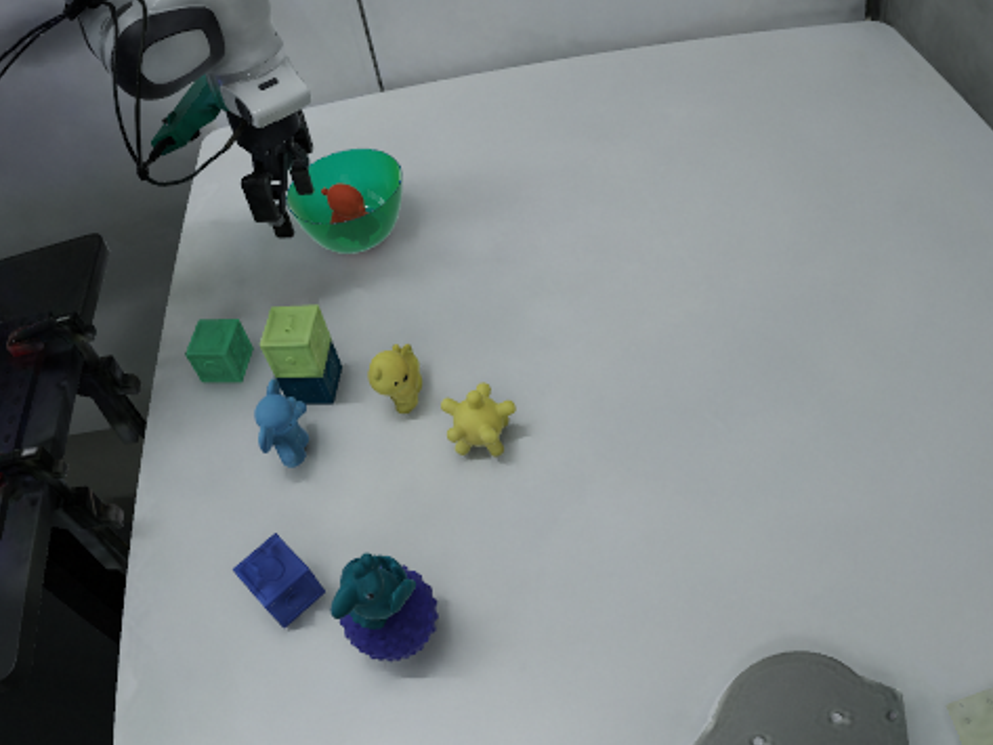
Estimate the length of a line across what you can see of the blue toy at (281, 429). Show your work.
True size ≈ 8.5 cm
Opposite edges: (278, 382), (284, 465)
Size in the image = √((284 - 278)² + (465 - 382)²) = 83 px
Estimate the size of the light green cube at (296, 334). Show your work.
True size ≈ 7.4 cm
Opposite edges: (296, 306), (296, 377)
Size in the image = 377 - 306 = 71 px
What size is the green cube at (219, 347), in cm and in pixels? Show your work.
True size ≈ 7.3 cm
Opposite edges: (219, 319), (219, 381)
Size in the image = 381 - 319 = 62 px
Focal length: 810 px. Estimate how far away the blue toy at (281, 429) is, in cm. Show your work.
Depth = focal length · true size / size in the image = 810 · 8.5 / 83 = 83.0 cm
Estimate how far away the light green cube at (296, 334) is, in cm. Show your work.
Depth = focal length · true size / size in the image = 810 · 7.4 / 71 = 84.4 cm
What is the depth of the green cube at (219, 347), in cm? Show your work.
Depth = focal length · true size / size in the image = 810 · 7.3 / 62 = 95.4 cm
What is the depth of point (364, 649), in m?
0.631
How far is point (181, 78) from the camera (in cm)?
71.3
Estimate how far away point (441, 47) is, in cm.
126.3
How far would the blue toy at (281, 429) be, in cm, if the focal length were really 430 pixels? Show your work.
Depth = focal length · true size / size in the image = 430 · 8.5 / 83 = 44.0 cm
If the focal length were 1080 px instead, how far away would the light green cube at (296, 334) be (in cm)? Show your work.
Depth = focal length · true size / size in the image = 1080 · 7.4 / 71 = 112.6 cm
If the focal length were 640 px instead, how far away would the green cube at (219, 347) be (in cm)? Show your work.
Depth = focal length · true size / size in the image = 640 · 7.3 / 62 = 75.4 cm
